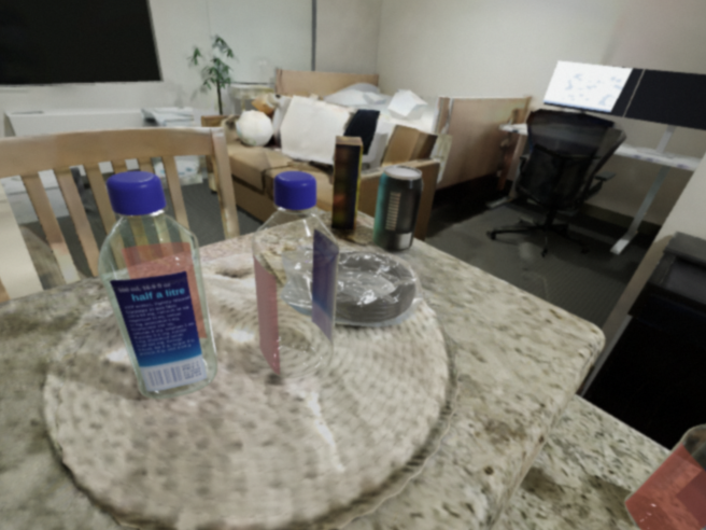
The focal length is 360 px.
For the black can at (401, 220) versus the clear water bottle at (293, 326), the deeper object is the black can.
The bar stool at (50, 150) has a depth from the camera of 24.5 in.
Comparing the surface at (321, 405) with the surface at (406, 497), the object at greater depth is the surface at (321, 405).
From the lens, the surface at (652, 250) is about 51.5 in away.
The clear water bottle at (293, 326) lies at a distance from the black can at (401, 220) of about 11.4 in.
The picture puts the surface at (527, 443) at a depth of 11.5 in.
